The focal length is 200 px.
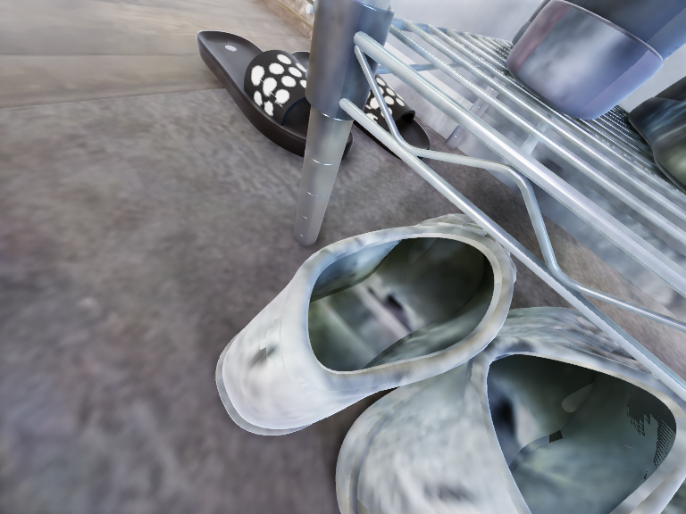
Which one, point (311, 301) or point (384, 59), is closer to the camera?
point (384, 59)

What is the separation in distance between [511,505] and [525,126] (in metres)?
0.129

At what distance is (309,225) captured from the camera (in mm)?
166

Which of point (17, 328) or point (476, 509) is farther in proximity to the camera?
point (17, 328)

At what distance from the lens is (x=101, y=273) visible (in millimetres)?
136

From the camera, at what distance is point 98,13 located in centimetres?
28.8

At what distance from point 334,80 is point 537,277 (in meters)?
0.348

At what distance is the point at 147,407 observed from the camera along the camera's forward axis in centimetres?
11.3

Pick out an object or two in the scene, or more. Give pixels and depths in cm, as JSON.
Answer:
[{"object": "wire shoe rack", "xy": [347, 70], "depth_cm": 7.9}, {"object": "polka dot slide sandal", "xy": [283, 82], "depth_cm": 23.3}, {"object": "pale grey shoe", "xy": [429, 307], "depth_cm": 16.7}]

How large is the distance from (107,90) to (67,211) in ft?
0.595

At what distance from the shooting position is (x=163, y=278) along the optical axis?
145 mm

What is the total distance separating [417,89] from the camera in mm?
67

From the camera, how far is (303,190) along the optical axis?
0.460 ft

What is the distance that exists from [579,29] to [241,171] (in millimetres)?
246

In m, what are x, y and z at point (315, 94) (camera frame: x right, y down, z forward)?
(-0.012, -0.072, 0.088)

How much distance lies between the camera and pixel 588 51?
0.088 metres

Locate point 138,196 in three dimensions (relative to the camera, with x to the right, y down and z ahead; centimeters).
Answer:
(-17.2, -5.1, 16.9)

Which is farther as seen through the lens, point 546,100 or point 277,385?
point 546,100
